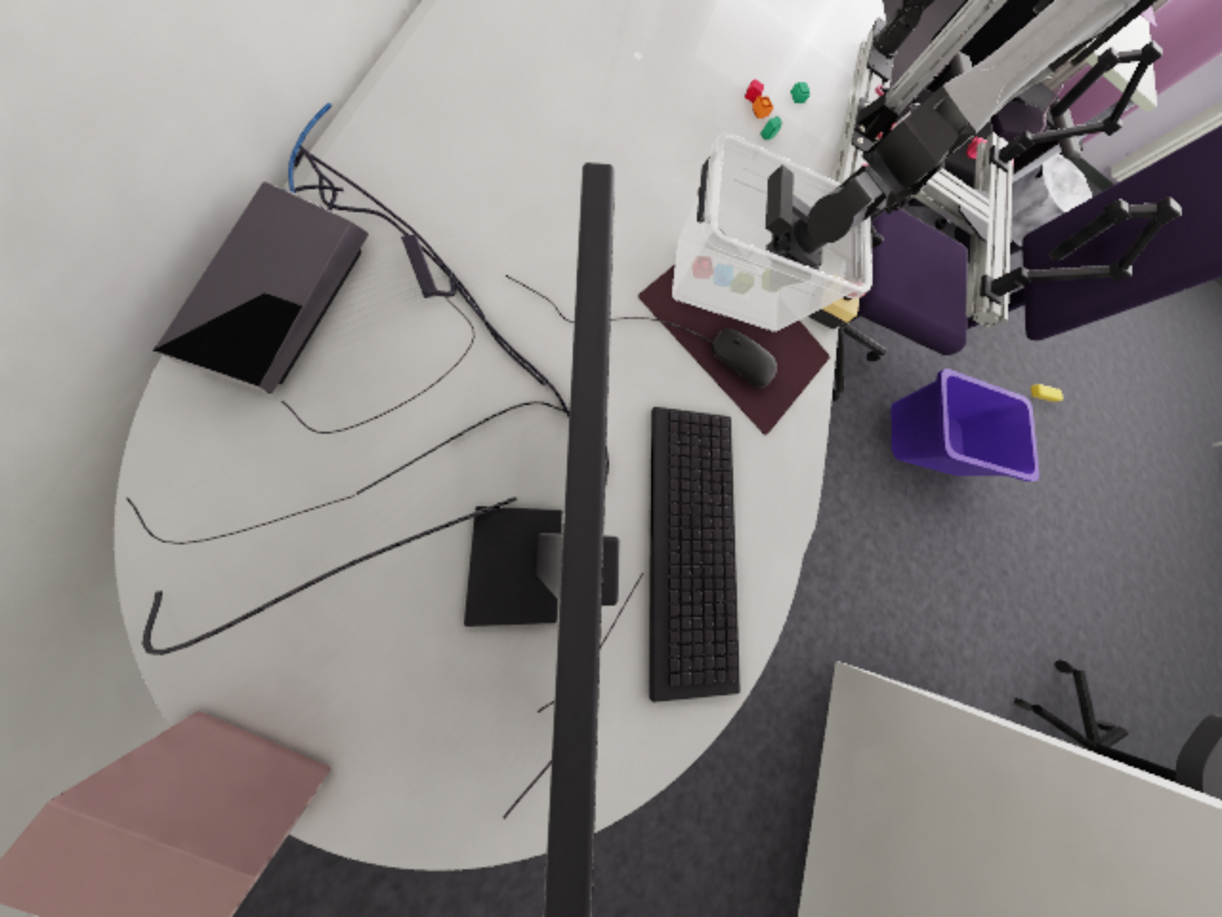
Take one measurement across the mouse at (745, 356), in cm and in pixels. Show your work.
Real span: about 12.5 cm
Edges: (718, 335), (772, 378)
Span in pixels = sqrt((772 - 718)^2 + (378 - 335)^2) = 69 px
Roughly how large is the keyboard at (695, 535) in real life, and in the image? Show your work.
Real span: about 44.6 cm
Edges: (695, 411), (695, 698)
Span in pixels = 698 - 411 = 287 px
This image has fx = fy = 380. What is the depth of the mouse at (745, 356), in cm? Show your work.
Distance = focal length * real span / span in pixels = 380 * 12.5 / 69 = 68.8 cm
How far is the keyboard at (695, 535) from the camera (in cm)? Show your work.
Distance = focal length * real span / span in pixels = 380 * 44.6 / 287 = 59.1 cm
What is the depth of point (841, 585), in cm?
158.7
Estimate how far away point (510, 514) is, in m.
0.54
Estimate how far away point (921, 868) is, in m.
1.05
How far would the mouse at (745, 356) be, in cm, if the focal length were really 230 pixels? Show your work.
Distance = focal length * real span / span in pixels = 230 * 12.5 / 69 = 41.7 cm
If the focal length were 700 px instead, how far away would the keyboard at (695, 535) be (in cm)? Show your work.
Distance = focal length * real span / span in pixels = 700 * 44.6 / 287 = 108.8 cm
